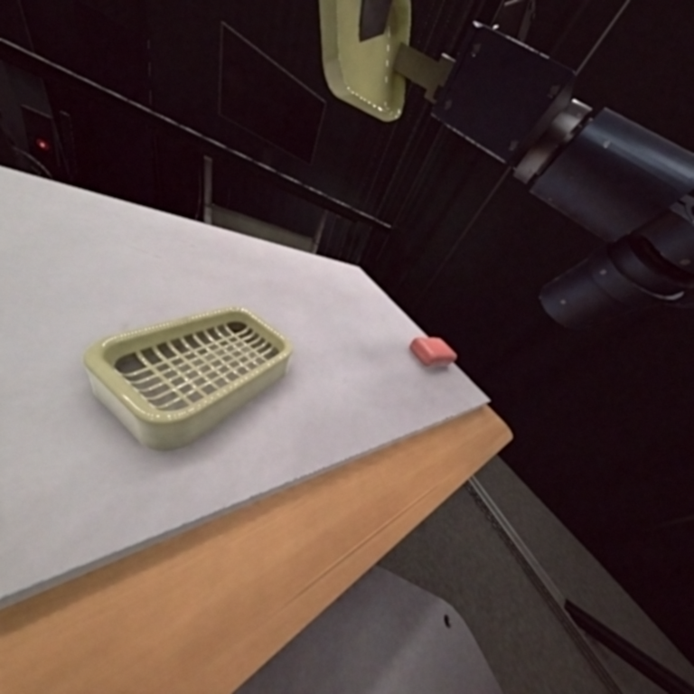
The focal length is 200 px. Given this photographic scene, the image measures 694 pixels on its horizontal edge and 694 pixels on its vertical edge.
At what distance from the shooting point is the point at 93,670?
0.085 m

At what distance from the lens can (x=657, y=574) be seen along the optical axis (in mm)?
851

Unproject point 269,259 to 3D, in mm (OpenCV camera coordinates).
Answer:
(-158, -178, 415)

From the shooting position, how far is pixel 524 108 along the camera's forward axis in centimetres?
13.4

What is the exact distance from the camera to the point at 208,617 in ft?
0.342

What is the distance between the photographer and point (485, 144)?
152 mm

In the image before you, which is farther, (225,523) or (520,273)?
(520,273)

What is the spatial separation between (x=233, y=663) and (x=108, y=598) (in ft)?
0.222

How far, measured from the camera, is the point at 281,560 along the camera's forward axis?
0.129 meters

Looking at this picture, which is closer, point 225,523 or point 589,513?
point 225,523

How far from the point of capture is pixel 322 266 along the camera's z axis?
51.7cm

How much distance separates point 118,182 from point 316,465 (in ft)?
6.609

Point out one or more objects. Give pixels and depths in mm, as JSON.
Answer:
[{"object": "pink soap bar", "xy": [441, 356], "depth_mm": 340}, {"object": "light green soap dish", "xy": [155, 429], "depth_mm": 117}]

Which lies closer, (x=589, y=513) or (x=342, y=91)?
(x=342, y=91)

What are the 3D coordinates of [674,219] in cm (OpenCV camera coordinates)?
(24.3, -9.5, 15.1)

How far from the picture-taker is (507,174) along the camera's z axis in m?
1.090

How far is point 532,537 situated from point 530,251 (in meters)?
1.357

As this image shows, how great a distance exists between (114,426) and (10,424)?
0.139 ft
